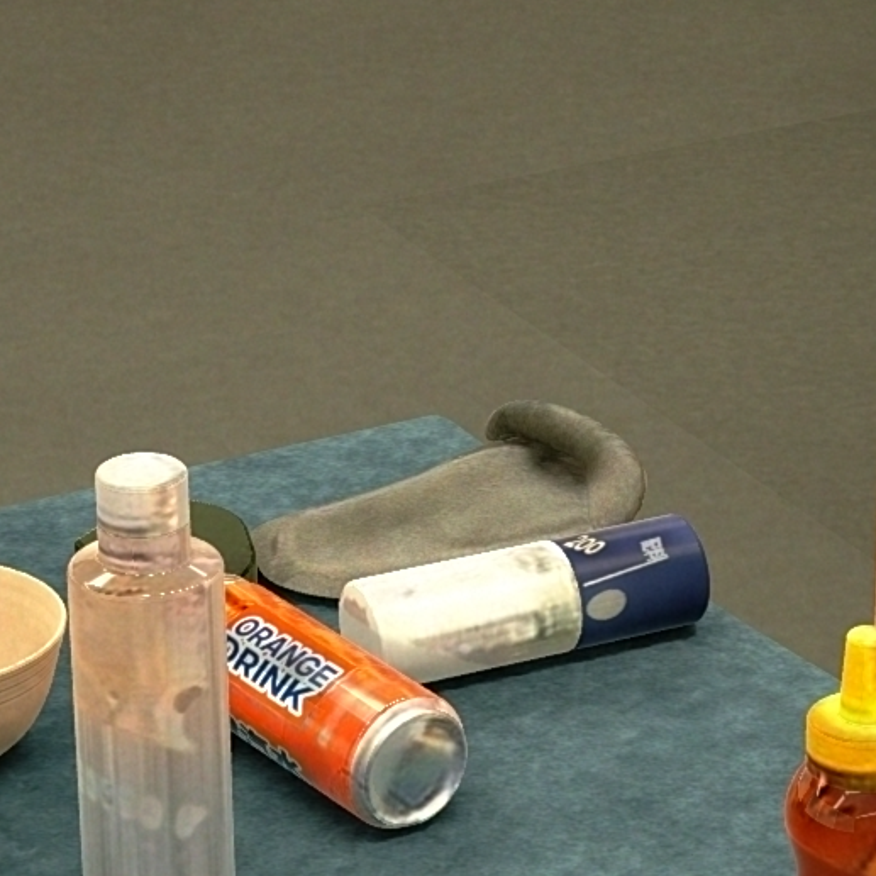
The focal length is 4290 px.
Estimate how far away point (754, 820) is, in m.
1.678
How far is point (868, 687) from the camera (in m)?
1.434
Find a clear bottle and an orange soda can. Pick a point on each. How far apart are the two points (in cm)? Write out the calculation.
Clear bottle: at (116, 602), depth ~ 151.7 cm
Orange soda can: at (338, 707), depth ~ 166.1 cm
Gap across the image ~ 8.7 cm
Depth gap = 166.1 - 151.7 = 14.4 cm
Straight-line distance = sqrt(gap across the image**2 + depth gap**2) = sqrt(8.7**2 + 14.4**2) = 16.8 cm
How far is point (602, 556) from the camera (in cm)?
179.7
